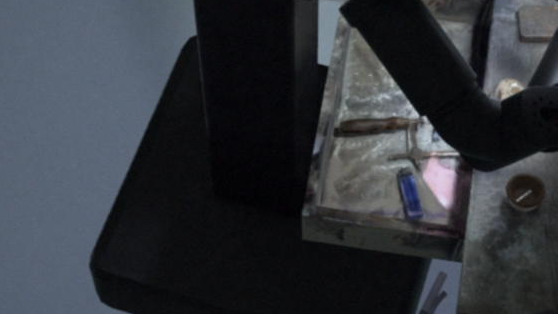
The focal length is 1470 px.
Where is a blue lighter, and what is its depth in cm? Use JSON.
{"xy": [413, 203], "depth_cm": 231.3}
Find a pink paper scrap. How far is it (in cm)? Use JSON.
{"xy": [437, 174], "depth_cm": 235.1}
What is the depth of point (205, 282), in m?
2.66
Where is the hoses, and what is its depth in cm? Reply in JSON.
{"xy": [431, 298], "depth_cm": 221.1}
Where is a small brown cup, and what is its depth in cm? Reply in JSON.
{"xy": [519, 181], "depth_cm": 219.0}
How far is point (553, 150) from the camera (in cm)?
187.3
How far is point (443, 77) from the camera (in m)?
1.75
